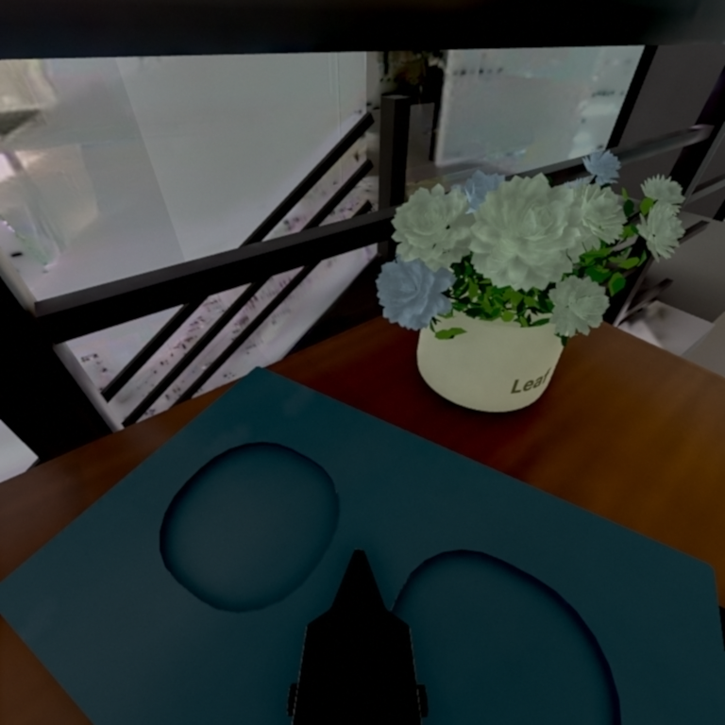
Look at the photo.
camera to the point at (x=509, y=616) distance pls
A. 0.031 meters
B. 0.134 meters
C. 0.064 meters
B. 0.134 meters
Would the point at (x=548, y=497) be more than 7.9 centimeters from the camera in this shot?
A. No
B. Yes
B. Yes
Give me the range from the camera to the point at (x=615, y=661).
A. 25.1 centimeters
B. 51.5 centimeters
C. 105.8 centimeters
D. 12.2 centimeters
D. 12.2 centimeters
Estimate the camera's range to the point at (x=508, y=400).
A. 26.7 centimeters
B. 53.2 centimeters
A. 26.7 centimeters
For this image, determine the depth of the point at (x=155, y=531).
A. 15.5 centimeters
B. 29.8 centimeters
A. 15.5 centimeters
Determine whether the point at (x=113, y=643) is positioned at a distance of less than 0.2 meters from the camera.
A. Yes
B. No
A. Yes
